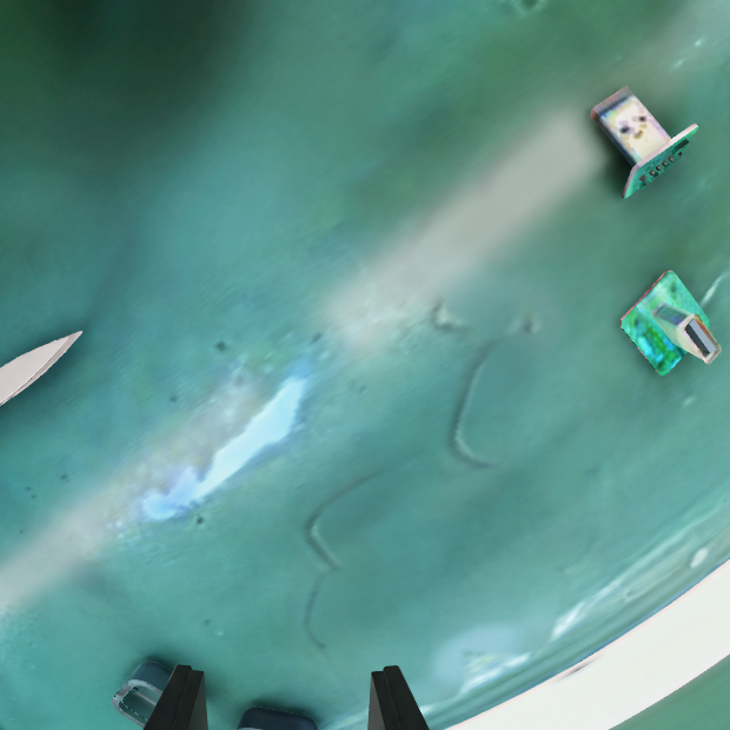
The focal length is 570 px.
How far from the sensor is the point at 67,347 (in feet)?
0.519

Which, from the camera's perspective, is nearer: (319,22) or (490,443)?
(319,22)

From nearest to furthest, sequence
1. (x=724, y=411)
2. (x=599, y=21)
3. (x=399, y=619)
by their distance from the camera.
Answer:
(x=599, y=21)
(x=724, y=411)
(x=399, y=619)

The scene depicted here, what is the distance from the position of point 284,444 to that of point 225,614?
0.073 m

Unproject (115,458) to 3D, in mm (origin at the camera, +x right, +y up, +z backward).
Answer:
(-80, -32, -172)

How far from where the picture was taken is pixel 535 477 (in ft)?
0.536

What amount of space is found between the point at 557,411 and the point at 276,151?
0.107m

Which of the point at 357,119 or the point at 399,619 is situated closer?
the point at 357,119

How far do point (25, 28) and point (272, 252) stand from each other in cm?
11.2

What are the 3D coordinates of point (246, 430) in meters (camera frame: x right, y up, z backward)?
(-0.035, -0.020, -0.165)

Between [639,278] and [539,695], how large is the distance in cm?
15.0

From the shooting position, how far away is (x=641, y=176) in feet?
0.414

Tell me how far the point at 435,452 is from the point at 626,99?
11.1 cm

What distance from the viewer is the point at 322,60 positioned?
0.135m

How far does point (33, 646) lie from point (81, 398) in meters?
0.136

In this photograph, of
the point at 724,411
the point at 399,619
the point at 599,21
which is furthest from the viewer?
the point at 399,619

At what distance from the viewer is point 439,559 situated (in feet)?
0.567

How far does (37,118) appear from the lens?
0.143 metres

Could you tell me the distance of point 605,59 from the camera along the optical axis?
5.12 inches

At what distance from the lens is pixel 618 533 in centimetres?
16.7

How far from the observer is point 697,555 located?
0.163 m

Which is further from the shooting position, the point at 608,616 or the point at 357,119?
the point at 608,616

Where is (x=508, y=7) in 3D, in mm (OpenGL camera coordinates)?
(41, 93, -128)
